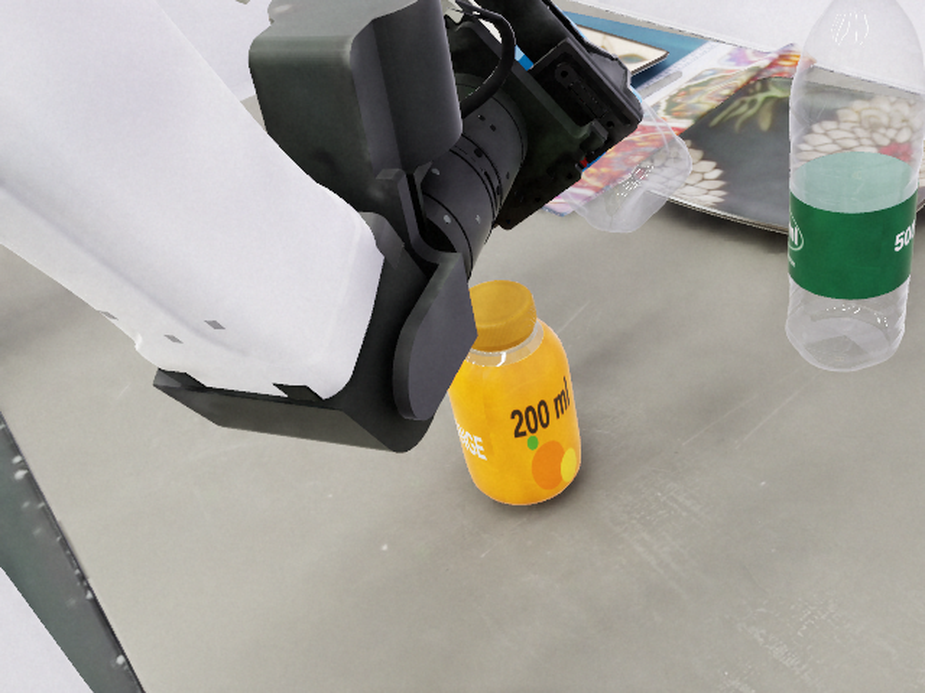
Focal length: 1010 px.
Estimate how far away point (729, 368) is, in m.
0.59
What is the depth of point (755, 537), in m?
0.49
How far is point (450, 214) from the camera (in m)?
0.36
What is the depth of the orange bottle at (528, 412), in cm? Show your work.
Real size: about 6.0 cm
Edge pixels: (458, 430), (573, 401)
Size in the image = sqrt((573 - 458)^2 + (430 - 401)^2) = 119 px
Distance = focal length * real size / size in the image = 1010 * 6.0 / 119 = 50.9 cm
